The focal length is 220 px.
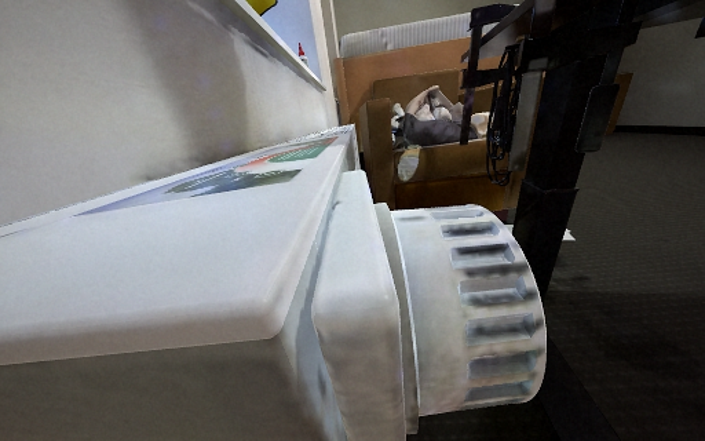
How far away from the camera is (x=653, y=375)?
0.509m

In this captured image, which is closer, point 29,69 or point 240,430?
point 240,430

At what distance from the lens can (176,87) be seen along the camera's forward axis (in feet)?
0.562

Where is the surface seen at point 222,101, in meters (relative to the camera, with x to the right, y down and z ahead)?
(-0.136, -0.125, 0.228)

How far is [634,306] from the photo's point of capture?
670 mm

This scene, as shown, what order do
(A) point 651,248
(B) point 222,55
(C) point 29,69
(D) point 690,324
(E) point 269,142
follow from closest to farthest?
(C) point 29,69 → (B) point 222,55 → (E) point 269,142 → (D) point 690,324 → (A) point 651,248

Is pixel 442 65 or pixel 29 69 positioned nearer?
pixel 29 69

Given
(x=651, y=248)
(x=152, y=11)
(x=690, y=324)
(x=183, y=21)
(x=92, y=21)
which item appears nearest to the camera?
(x=92, y=21)

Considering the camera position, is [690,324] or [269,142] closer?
[269,142]

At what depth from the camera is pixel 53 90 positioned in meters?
0.100

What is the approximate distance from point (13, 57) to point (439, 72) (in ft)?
5.532

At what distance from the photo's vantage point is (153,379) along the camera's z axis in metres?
0.029

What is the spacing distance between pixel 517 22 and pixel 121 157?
50.0 cm

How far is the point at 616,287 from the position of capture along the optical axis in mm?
741

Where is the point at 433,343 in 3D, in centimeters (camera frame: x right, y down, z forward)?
(1.7, 2.6, 4.6)

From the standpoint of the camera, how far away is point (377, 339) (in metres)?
0.028

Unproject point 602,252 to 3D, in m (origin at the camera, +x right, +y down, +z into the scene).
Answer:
(1.034, 0.134, 0.902)

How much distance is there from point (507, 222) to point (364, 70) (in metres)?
1.319

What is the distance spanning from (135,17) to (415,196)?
41.72 inches

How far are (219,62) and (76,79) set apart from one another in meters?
0.155

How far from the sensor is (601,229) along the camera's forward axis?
1.049 metres

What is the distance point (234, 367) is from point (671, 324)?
3.632ft

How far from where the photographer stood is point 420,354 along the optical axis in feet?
0.150
